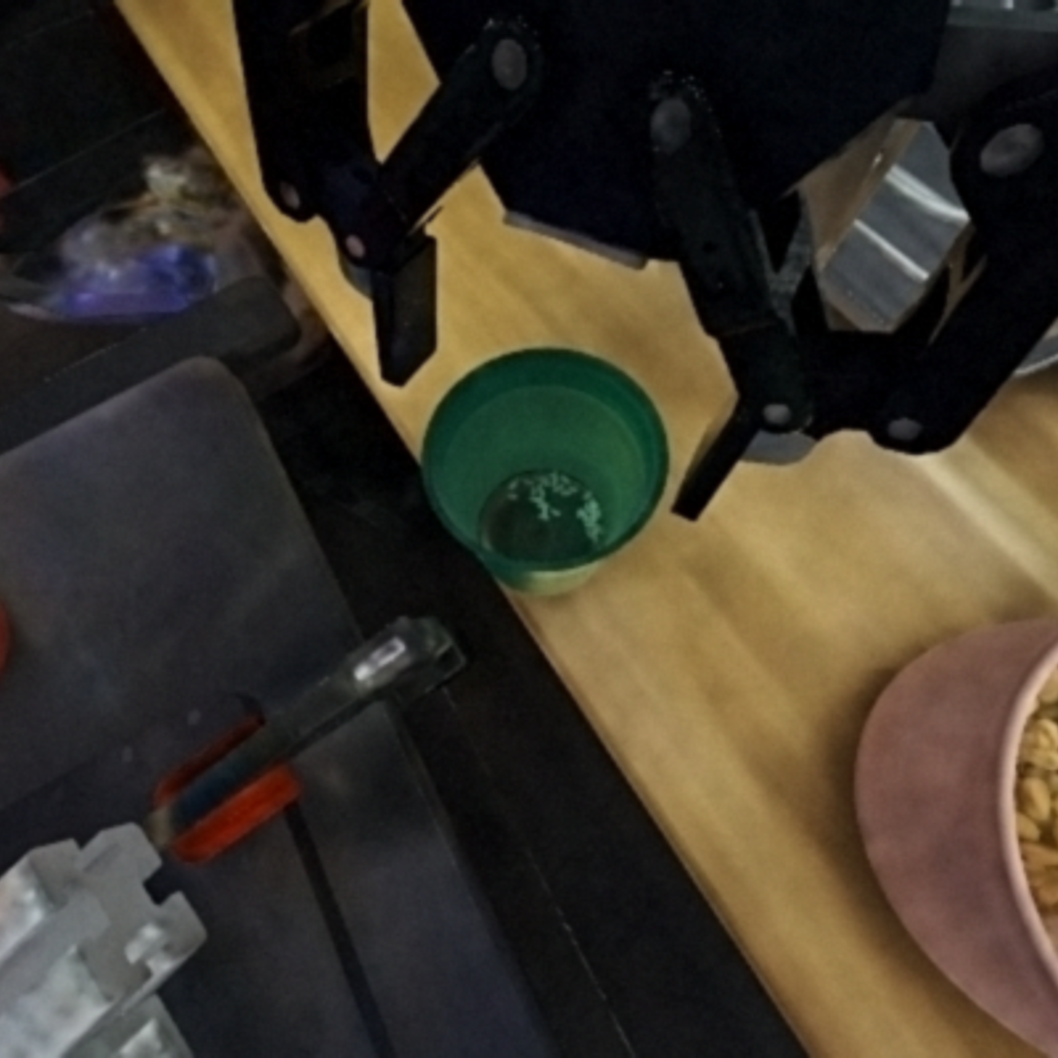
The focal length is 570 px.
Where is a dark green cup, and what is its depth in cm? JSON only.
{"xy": [517, 453], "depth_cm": 24.0}
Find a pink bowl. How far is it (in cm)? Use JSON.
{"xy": [937, 781], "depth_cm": 15.4}
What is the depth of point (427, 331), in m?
0.171
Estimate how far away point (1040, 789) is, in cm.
18.0
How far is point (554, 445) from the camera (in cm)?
23.6
